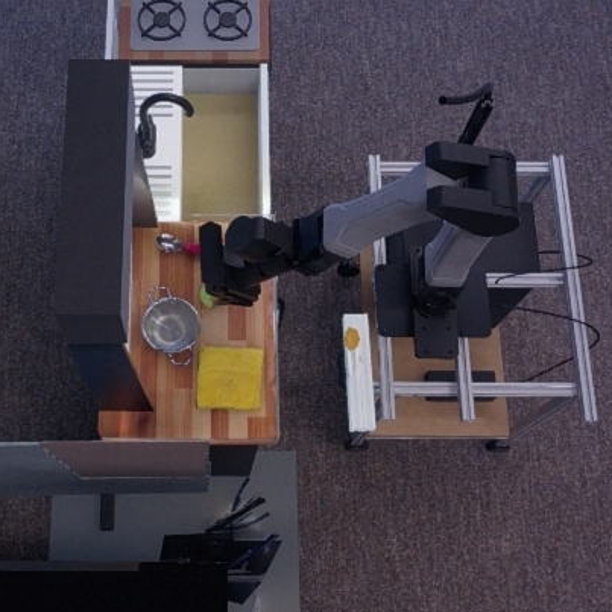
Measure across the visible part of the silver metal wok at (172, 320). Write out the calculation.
Actual span ≈ 9.4 cm
Edge pixels: (153, 347), (187, 302)
Span in the image = √((187 − 153)² + (347 − 302)²) = 56 px
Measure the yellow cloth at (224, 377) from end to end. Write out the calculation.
Actual span ≈ 10.4 cm
Edge pixels: (197, 376), (261, 380)
Span in the image = √((261 − 197)² + (380 − 376)²) = 64 px
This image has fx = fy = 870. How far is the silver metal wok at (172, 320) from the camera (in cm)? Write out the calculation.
Distance from the camera = focal length × actual span / span in the image = 870 × 9.4 / 56 = 146.0 cm
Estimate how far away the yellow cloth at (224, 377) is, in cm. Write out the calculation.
Distance from the camera = focal length × actual span / span in the image = 870 × 10.4 / 64 = 141.4 cm
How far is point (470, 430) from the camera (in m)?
1.762
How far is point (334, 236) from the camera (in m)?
1.190
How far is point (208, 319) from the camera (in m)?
1.464
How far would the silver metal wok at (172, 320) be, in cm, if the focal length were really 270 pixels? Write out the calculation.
Distance from the camera = focal length × actual span / span in the image = 270 × 9.4 / 56 = 45.3 cm
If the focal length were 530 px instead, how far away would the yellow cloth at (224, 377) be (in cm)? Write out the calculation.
Distance from the camera = focal length × actual span / span in the image = 530 × 10.4 / 64 = 86.1 cm
